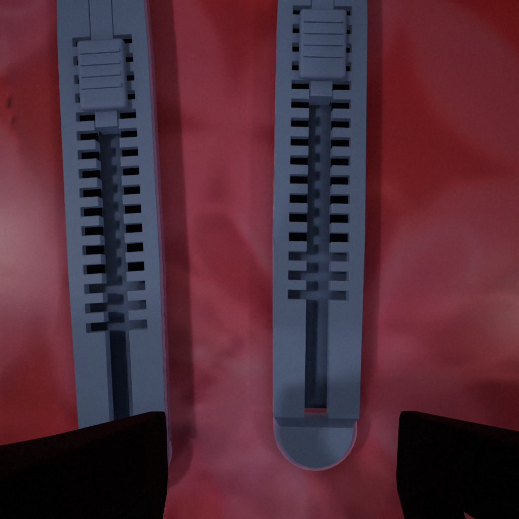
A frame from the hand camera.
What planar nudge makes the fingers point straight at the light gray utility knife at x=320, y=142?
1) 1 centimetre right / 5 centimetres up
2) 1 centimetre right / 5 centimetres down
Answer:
1)
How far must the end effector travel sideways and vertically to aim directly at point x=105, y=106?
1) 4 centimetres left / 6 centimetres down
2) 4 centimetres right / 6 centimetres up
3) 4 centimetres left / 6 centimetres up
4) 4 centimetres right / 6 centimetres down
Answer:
3)
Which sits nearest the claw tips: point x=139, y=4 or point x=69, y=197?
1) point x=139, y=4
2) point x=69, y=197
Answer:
2)
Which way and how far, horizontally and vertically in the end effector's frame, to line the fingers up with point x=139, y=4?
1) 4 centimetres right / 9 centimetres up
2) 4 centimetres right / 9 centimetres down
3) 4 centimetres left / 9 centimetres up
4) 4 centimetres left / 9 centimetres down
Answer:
3)
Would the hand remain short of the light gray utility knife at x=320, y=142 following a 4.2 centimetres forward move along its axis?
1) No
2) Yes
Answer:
2)
